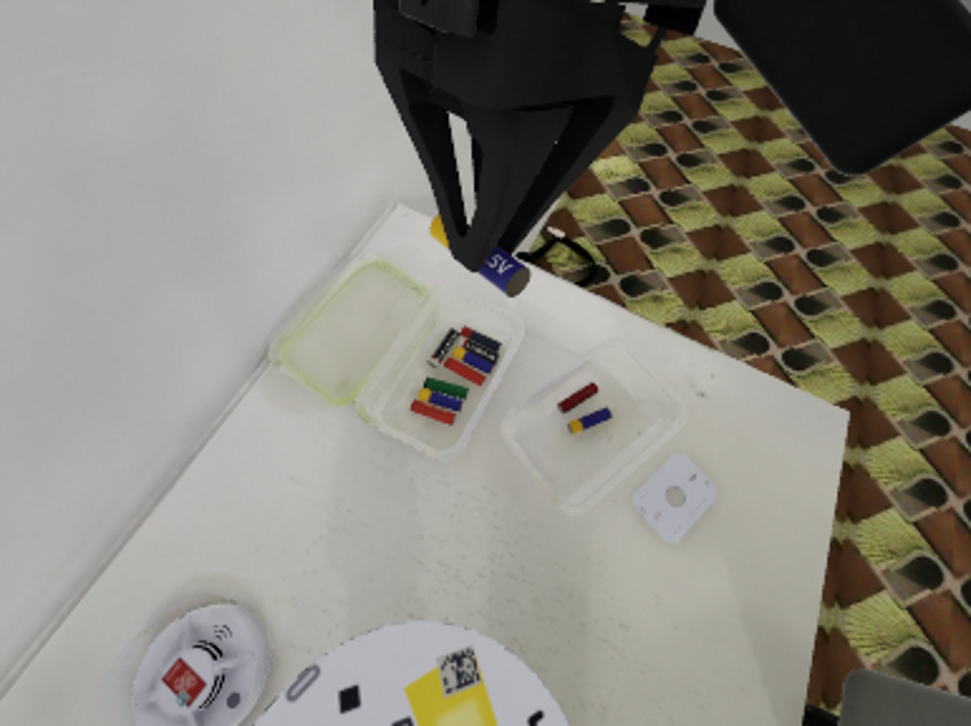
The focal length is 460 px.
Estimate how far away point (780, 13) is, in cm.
7.6
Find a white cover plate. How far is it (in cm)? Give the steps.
Pixel: (669, 523)
Edge pixels: (649, 524), (702, 471)
Span in the image = √((702 − 649)² + (524 − 471)²) = 75 px
True span ≈ 8.1 cm
Distance = focal length × true span ÷ span in the image = 460 × 8.1 ÷ 75 = 49.7 cm
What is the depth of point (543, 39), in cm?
10.4
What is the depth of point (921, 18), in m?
0.065
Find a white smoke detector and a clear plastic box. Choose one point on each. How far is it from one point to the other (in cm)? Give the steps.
White smoke detector: pixel (230, 651), depth ≈ 38.0 cm
Clear plastic box: pixel (561, 472), depth ≈ 48.3 cm
Difference across the image ≈ 30.6 cm
Depth difference = 48.3 − 38.0 = 10.3 cm
Straight-line distance = √(difference across the image² + depth difference²) = √(30.6² + 10.3²) = 32.3 cm
